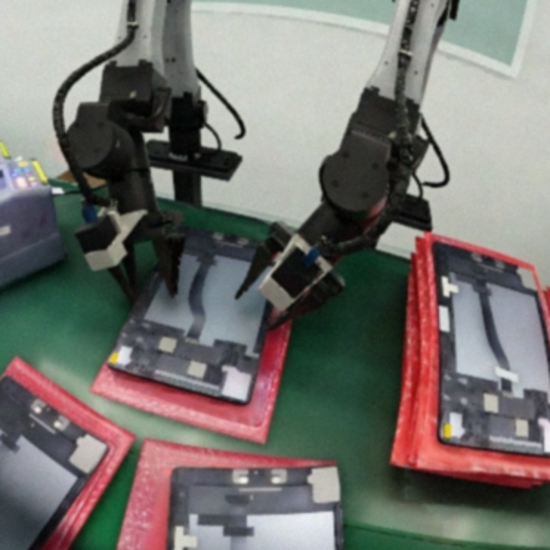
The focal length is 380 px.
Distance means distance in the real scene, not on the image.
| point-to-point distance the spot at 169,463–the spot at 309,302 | 217 millimeters |
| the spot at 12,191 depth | 370 millimeters |
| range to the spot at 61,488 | 276 millimeters |
